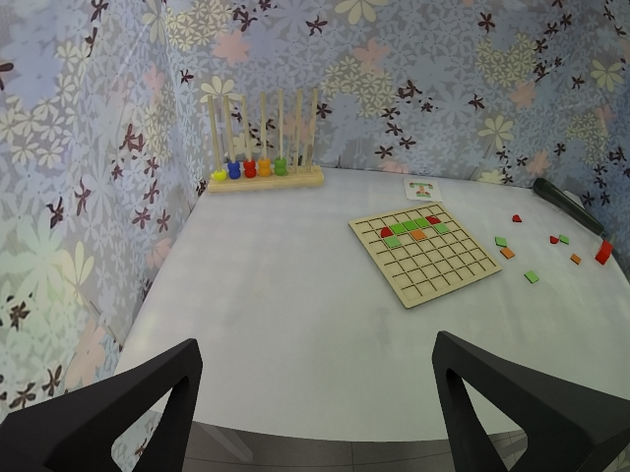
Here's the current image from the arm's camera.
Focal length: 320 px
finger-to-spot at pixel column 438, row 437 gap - 33 centimetres
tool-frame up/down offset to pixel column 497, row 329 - 22 centimetres down
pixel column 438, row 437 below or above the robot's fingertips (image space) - below
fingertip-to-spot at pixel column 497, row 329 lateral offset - 29 centimetres right
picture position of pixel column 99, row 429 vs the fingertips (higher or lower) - lower
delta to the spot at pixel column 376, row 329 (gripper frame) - 9 centimetres right, 21 centimetres down, 28 centimetres forward
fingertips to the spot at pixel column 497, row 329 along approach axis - 27 centimetres
